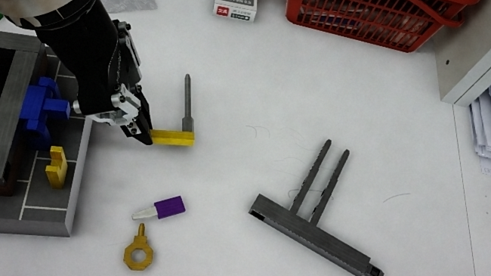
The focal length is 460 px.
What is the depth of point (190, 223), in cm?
46.0
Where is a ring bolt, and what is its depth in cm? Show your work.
Position in the image: (140, 240)
Opposite edges: (136, 270), (142, 223)
Size in pixels = sqrt((142 - 136)^2 + (270 - 223)^2) = 47 px
Real size: about 4.6 cm
Distance = focal length * real size / size in pixels = 460 * 4.6 / 47 = 45.0 cm
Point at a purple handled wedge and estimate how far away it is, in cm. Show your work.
Position in the image: (176, 208)
Opposite edges: (132, 217), (183, 203)
Size in pixels = sqrt((183 - 132)^2 + (217 - 203)^2) = 53 px
Real size: about 5.2 cm
Distance = focal length * real size / size in pixels = 460 * 5.2 / 53 = 45.1 cm
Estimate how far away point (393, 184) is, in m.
0.536
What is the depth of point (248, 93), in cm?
55.5
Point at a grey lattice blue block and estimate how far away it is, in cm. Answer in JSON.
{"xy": [20, 76], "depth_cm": 41.2}
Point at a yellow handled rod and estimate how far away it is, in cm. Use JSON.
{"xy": [177, 135], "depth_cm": 46.4}
